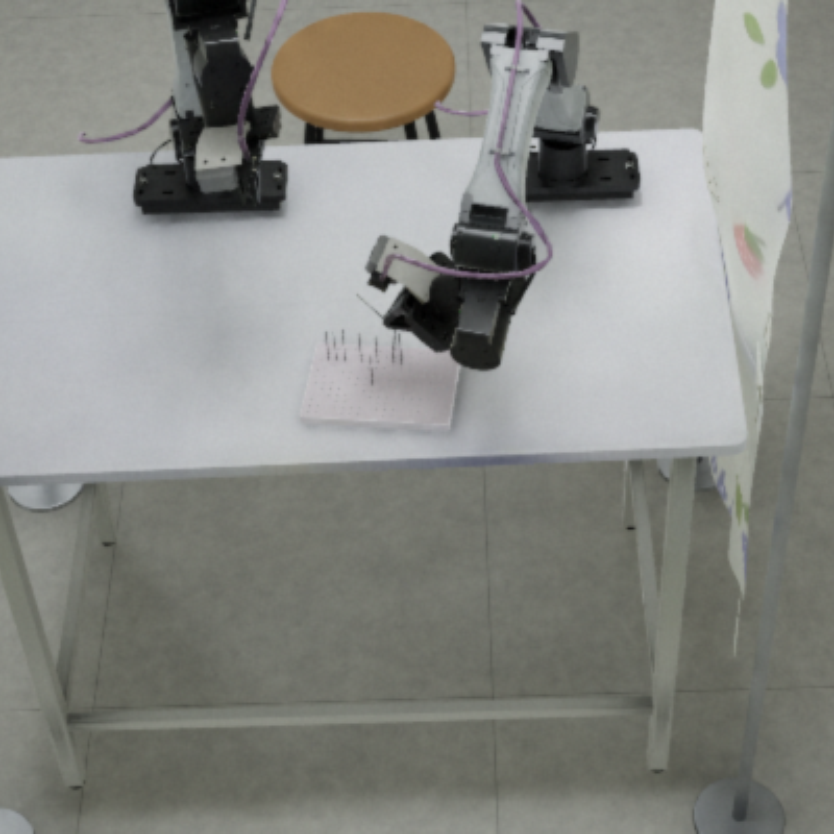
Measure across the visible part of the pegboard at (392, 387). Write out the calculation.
True size ≈ 17.7 cm
Edges: (309, 382), (456, 391)
Size in pixels = √((456 - 309)² + (391 - 382)²) = 147 px
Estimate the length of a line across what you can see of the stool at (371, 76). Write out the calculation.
True size ≈ 30.4 cm
Edges: (271, 81), (454, 73)
Size in pixels = √((454 - 271)² + (81 - 73)²) = 183 px
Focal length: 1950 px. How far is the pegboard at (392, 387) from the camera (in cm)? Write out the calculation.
Distance from the camera = focal length · true size / size in pixels = 1950 · 17.7 / 147 = 234.8 cm
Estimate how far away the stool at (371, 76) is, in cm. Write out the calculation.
Distance from the camera = focal length · true size / size in pixels = 1950 · 30.4 / 183 = 323.9 cm
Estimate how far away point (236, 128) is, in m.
2.10
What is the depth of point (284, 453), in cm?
227.0
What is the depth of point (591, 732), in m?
2.87
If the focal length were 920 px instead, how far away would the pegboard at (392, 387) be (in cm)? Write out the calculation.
Distance from the camera = focal length · true size / size in pixels = 920 · 17.7 / 147 = 110.8 cm
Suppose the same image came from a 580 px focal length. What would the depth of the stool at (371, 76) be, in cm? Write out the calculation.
Distance from the camera = focal length · true size / size in pixels = 580 · 30.4 / 183 = 96.3 cm
